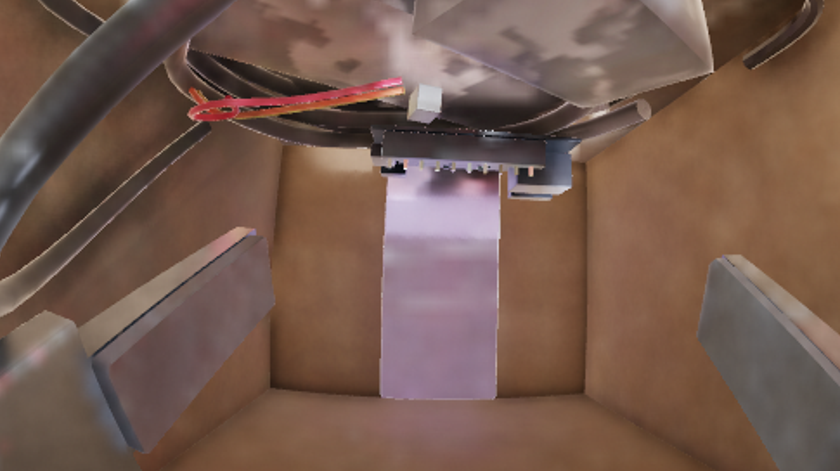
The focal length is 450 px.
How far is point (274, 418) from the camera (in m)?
0.196
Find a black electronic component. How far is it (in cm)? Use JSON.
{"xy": [454, 149], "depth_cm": 14.0}
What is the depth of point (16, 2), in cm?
5.4
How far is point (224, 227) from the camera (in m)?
0.192
